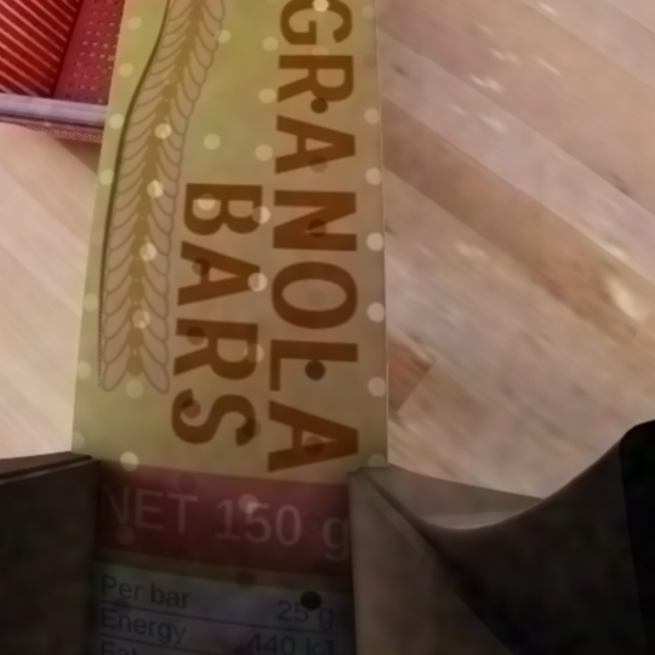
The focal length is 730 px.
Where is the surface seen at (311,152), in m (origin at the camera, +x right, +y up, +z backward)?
(-0.002, 0.021, -0.083)

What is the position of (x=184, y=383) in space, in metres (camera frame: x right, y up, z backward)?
(-0.016, -0.006, -0.079)

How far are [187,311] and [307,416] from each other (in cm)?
1.8

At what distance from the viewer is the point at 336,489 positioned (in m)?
0.075

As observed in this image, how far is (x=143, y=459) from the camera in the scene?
78 millimetres

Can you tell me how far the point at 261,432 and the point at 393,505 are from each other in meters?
0.028

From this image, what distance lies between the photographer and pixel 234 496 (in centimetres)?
7.6

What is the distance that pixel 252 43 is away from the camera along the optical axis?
0.087m

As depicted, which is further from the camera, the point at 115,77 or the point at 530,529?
the point at 115,77

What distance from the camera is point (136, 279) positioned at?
8.2 cm

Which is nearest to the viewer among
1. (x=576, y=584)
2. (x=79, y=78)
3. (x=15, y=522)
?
(x=576, y=584)

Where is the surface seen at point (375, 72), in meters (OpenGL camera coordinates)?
(0.006, 0.031, -0.085)

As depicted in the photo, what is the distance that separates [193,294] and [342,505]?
0.028 metres

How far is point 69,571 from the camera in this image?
0.068 m

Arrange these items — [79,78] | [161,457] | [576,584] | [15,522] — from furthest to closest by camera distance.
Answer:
[79,78]
[161,457]
[15,522]
[576,584]

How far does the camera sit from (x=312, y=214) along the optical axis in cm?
8.2

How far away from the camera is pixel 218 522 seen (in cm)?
7.6

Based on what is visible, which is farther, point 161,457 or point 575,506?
point 161,457

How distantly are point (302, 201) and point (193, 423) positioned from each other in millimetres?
28

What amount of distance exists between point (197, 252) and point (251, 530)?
0.032 metres

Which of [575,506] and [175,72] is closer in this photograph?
[575,506]

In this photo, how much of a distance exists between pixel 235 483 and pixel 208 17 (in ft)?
0.194

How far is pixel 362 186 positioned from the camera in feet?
0.269
